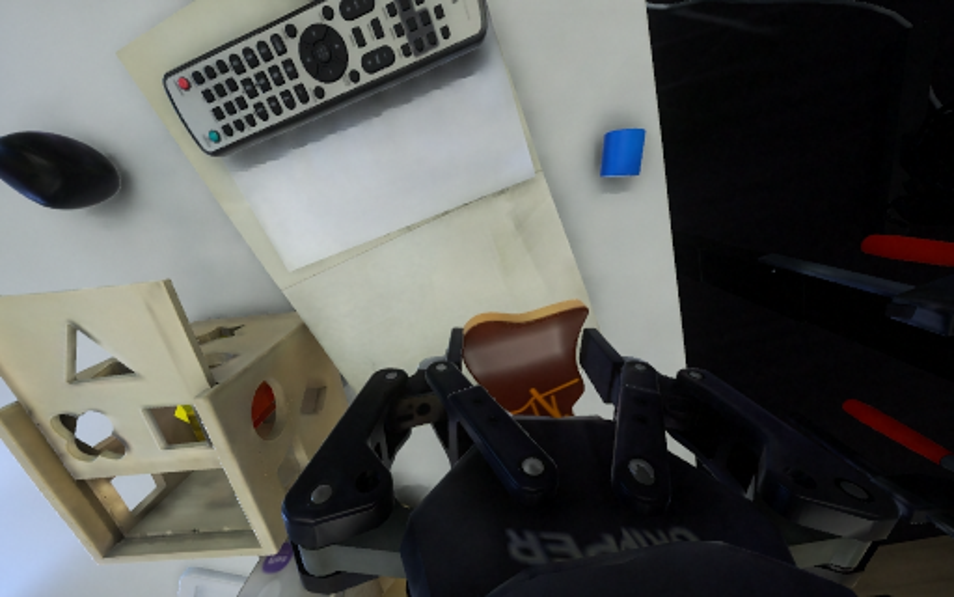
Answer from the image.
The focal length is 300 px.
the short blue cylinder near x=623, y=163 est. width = 31 mm.
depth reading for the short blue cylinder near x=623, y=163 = 239 mm.
